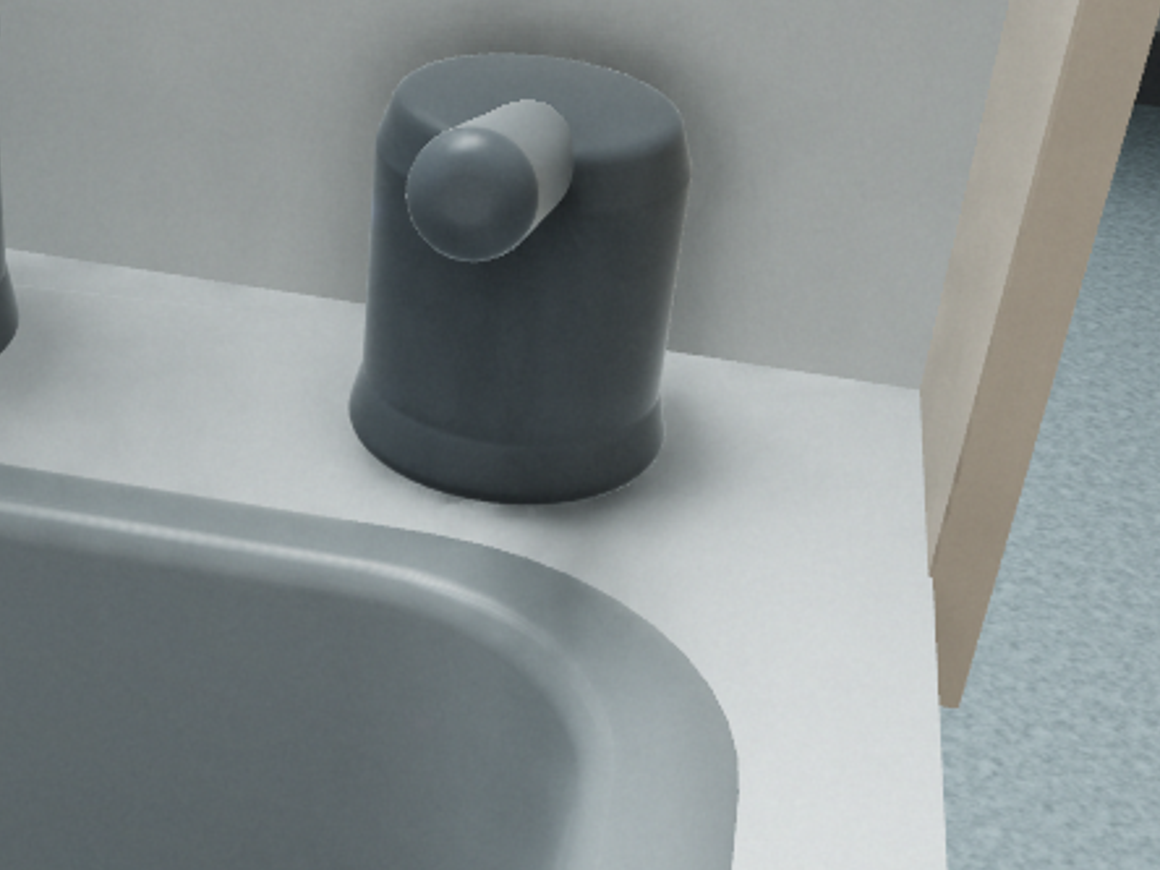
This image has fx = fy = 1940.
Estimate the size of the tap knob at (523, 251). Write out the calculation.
True size ≈ 5.1 cm
Edge pixels: (498, 503), (543, 55)
Apparent size = √((543 - 498)² + (503 - 55)²) = 450 px
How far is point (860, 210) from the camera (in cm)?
24.7
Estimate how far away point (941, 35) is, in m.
0.234
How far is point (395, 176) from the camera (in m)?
0.211
